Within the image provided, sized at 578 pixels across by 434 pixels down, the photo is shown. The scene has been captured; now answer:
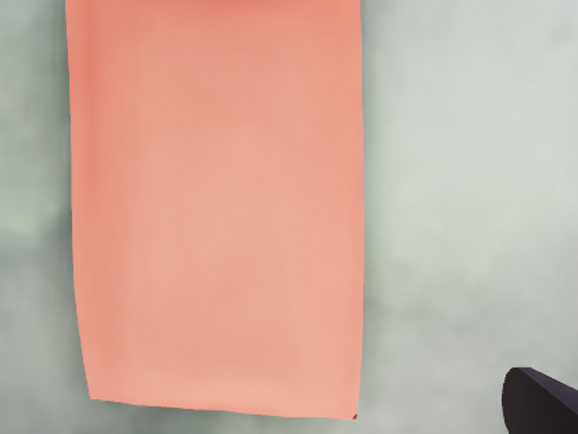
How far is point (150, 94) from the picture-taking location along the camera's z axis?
0.311 feet

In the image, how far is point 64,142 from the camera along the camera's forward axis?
0.348ft

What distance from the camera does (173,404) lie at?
5.27 inches

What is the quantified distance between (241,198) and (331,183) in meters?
0.016

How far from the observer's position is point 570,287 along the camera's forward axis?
13.0cm

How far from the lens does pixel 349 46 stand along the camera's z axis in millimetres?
98

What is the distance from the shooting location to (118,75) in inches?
3.67

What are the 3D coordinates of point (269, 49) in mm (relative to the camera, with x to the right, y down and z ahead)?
(-3, -26, 93)

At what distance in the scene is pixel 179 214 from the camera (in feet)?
0.350

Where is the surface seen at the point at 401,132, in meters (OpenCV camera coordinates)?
(0.020, -0.015, 0.110)

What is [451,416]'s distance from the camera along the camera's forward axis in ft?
0.486

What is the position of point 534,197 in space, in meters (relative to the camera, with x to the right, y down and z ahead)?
(0.050, -0.004, 0.118)

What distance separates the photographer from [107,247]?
0.111m
